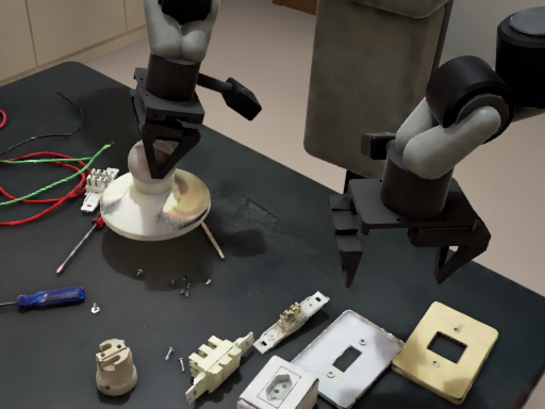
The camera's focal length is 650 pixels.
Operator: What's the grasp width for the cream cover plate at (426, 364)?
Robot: Best guess: 8.3 cm.
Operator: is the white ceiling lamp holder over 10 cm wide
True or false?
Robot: false
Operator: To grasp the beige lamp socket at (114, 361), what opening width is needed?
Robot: 3.9 cm, roughly.
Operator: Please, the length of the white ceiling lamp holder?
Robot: It's 13.7 cm long.
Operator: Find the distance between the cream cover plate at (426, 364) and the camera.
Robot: The camera is 71.0 cm from the cream cover plate at (426, 364).
